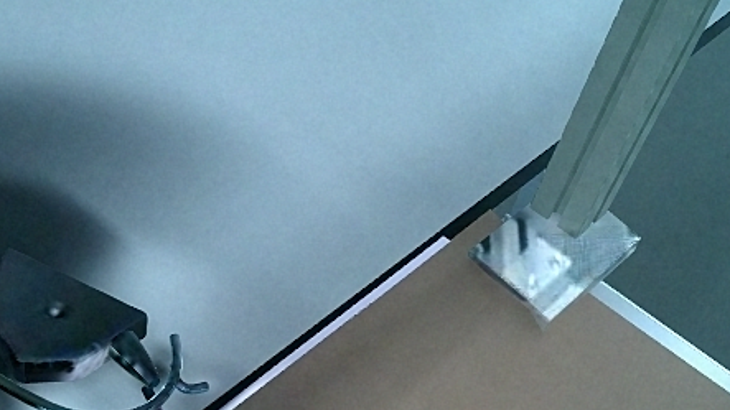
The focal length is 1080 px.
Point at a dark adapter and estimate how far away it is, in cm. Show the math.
Pixel: (53, 340)
Edges: (32, 383), (80, 281)
Size in pixels = √((80 - 32)² + (383 - 281)²) = 113 px
Physical size ≈ 6.9 cm
Distance = focal length · physical size / size in pixels = 1080 · 6.9 / 113 = 65.9 cm
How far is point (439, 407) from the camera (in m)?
0.647
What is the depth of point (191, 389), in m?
0.617
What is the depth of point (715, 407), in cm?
67.2
